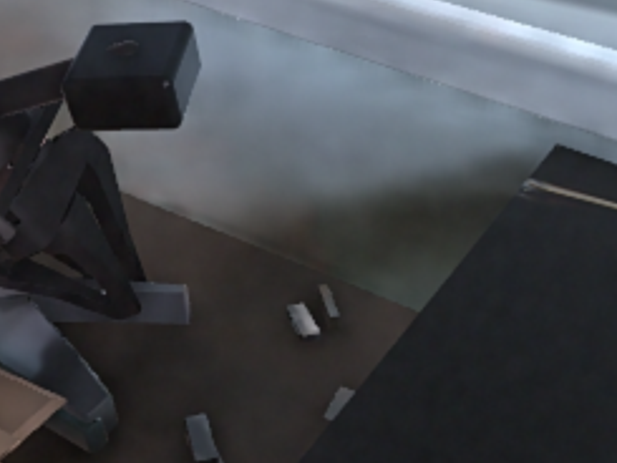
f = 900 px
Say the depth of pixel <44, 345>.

~39.4 centimeters.

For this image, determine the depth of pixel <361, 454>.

~23.4 centimeters.

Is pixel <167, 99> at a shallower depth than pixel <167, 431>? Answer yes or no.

Yes.

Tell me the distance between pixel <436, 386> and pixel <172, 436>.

~16.8 centimeters.

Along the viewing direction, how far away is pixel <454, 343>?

~27.0 centimeters.

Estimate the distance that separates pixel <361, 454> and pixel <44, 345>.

~20.7 centimeters.

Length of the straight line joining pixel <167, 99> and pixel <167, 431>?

~15.5 centimeters.

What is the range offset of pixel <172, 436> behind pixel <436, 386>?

~13.1 centimeters.

